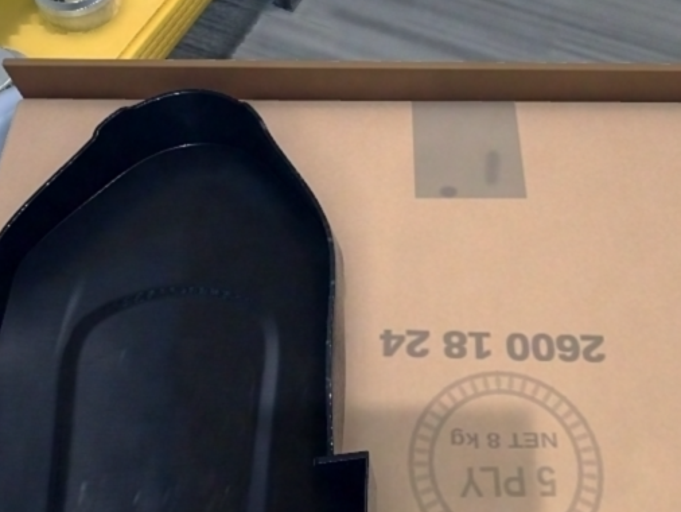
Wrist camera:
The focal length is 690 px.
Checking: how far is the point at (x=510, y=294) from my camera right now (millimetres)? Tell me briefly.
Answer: It's roughly 268 mm from the lens.
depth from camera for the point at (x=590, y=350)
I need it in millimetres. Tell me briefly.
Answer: About 255 mm from the camera.
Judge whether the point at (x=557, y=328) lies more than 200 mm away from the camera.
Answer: yes
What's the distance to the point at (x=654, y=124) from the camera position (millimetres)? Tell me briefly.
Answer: Maybe 308 mm.
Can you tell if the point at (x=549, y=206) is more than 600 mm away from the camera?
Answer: no
